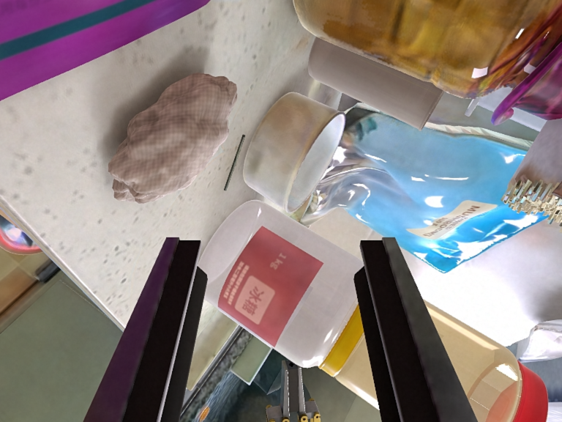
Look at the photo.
Q1. How far off is the short beige cylinder at (293, 126) from pixel (70, 319)?
A1. About 125.3 centimetres.

Q2. what depth is pixel (70, 319) at
A2. About 127.4 centimetres.

Q3. Q: distance between pixel (53, 374) and pixel (375, 135)?
A3. About 126.1 centimetres.

Q4. Depth to pixel (53, 374), please.
A4. About 118.2 centimetres.

Q5. Is pixel (410, 371) or the short beige cylinder at (293, 126) the nearer one?
A5. Pixel (410, 371).

Q6. Looking from the camera, how much further away is pixel (350, 201) than pixel (323, 184)?
A6. About 10.0 centimetres.

Q7. What is the depth value of pixel (462, 166)?
A7. About 44.2 centimetres.

Q8. If I drew a straight line from pixel (350, 201) to pixel (462, 166), how long would it be?
A8. About 21.4 centimetres.

